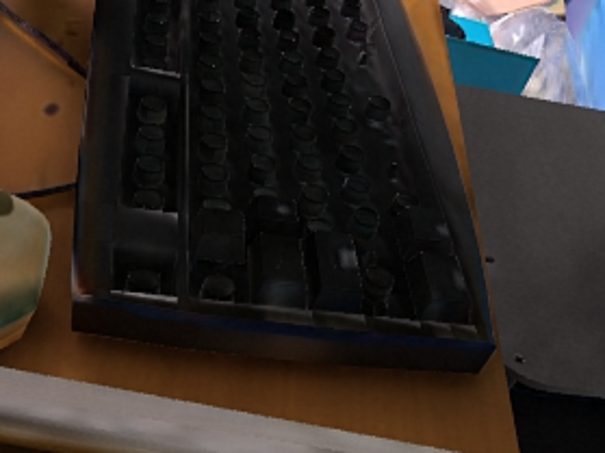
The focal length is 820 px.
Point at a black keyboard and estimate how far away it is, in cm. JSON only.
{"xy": [222, 68], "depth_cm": 36.2}
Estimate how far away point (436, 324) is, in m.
0.273
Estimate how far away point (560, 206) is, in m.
1.031
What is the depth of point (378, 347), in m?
0.268
